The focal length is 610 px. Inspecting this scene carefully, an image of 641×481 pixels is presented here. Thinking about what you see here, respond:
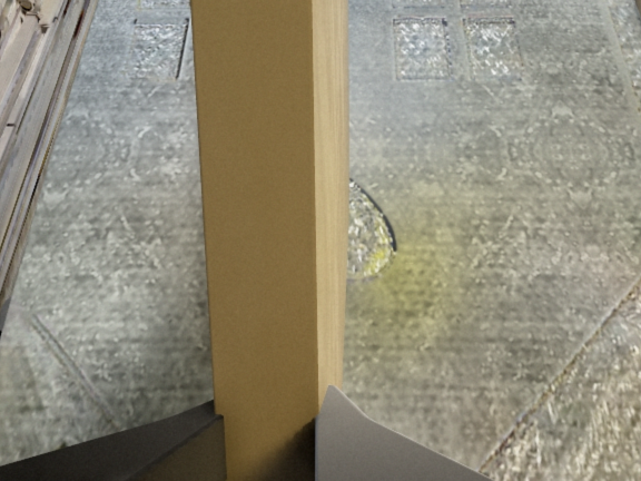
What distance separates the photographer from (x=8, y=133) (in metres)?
1.275

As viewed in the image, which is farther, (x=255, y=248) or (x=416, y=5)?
(x=416, y=5)

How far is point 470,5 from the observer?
67.8 centimetres

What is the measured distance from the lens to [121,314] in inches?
20.07

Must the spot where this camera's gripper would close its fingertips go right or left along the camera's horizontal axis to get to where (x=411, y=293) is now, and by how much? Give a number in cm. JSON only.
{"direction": "right", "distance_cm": 8.1}

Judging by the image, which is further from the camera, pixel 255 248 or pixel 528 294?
pixel 528 294

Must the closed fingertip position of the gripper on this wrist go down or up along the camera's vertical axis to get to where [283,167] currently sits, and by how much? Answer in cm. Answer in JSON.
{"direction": "up", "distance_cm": 4.3}

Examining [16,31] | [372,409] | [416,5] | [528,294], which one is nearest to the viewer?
[372,409]

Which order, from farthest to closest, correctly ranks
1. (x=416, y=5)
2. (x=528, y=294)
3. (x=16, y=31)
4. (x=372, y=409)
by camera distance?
1. (x=16, y=31)
2. (x=416, y=5)
3. (x=528, y=294)
4. (x=372, y=409)

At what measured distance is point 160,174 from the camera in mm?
580

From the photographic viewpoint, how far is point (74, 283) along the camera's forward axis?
52.6 cm

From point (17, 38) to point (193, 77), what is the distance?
2.981 ft

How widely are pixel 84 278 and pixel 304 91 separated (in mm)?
497

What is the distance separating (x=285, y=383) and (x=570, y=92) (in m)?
0.610

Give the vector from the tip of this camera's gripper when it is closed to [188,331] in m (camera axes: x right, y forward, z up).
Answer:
(-0.101, 0.382, -0.040)

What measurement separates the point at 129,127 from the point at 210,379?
0.897 ft

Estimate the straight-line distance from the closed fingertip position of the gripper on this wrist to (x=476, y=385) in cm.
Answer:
38.0

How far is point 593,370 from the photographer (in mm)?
469

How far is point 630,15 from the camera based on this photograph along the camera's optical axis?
660 millimetres

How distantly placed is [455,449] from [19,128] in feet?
3.960

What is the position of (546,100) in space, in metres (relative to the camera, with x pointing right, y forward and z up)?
(0.227, 0.606, 0.140)

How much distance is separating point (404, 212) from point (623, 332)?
20.7cm

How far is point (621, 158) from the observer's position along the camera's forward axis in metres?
0.567

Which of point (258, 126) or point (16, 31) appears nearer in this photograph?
point (258, 126)

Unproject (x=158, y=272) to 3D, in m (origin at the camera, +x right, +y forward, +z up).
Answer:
(-0.137, 0.528, -0.027)

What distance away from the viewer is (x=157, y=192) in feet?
1.869

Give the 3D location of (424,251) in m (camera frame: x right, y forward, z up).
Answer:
(0.090, 0.528, -0.009)
